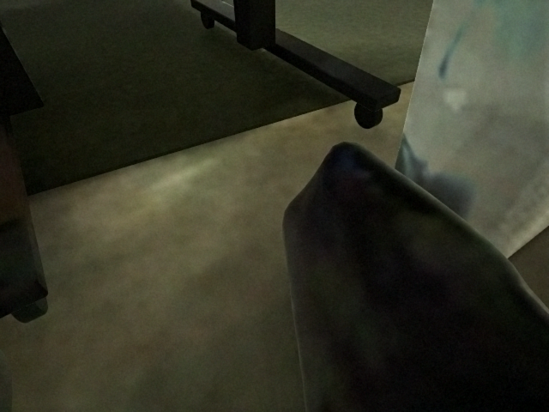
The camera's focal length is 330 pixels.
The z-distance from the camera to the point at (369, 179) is 8.9 inches.
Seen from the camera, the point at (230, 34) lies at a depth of 43.0 inches.
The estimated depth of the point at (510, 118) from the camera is 13.5 inches.
